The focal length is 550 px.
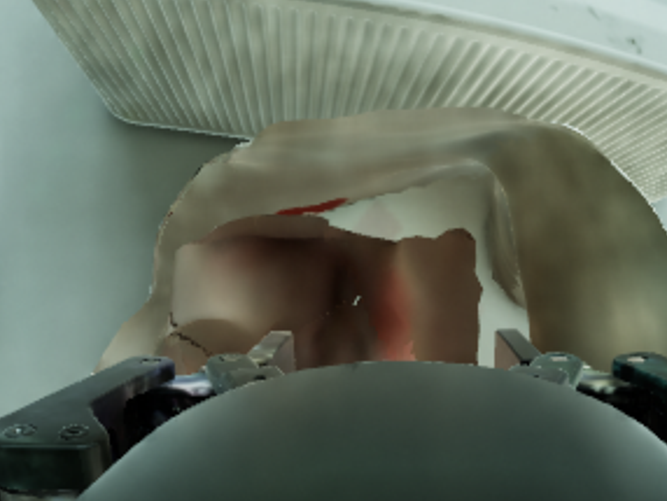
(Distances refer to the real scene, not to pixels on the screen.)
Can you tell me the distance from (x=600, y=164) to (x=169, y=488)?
0.17 m

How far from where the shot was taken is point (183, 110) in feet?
0.94

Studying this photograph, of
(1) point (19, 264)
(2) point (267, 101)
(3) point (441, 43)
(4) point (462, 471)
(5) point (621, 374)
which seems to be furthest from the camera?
(1) point (19, 264)

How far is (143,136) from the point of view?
0.31 m

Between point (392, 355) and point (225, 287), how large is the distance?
0.07 m

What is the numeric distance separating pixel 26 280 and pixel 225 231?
17.4 cm

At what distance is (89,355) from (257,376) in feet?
0.79

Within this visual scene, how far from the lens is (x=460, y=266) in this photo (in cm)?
25.8

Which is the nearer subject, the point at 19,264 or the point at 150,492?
the point at 150,492

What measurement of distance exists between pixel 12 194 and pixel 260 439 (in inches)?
13.46

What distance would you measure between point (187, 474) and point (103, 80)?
0.26m

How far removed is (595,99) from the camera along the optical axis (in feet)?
0.64

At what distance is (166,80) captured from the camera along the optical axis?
24.4cm

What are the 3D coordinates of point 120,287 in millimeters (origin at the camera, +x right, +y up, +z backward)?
(-126, -23, -306)

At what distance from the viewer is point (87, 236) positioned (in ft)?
1.01

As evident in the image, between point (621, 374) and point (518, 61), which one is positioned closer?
point (621, 374)

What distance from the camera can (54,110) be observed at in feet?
1.02

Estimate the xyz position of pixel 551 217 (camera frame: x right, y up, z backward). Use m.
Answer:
(0.080, 0.012, -0.189)

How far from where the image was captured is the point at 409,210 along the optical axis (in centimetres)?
31.7

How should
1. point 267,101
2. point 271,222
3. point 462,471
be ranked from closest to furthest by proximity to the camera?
point 462,471
point 271,222
point 267,101

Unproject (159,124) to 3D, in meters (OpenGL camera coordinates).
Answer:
(-0.104, 0.073, -0.307)

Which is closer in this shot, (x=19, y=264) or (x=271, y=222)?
(x=271, y=222)

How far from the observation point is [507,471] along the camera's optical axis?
2.4cm
